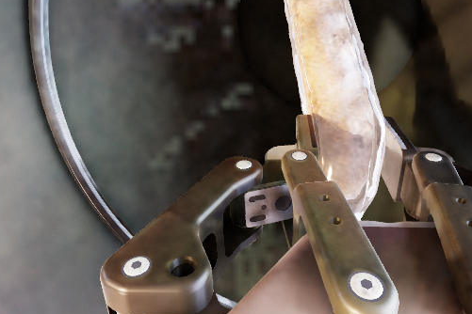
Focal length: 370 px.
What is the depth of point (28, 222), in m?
0.136
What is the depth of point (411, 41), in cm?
32.4
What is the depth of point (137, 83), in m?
0.201
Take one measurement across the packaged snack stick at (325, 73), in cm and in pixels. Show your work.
Physical size ≈ 3.3 cm
Edges: (297, 80), (368, 64)
Apparent size = √((368 - 297)² + (80 - 64)²) = 73 px
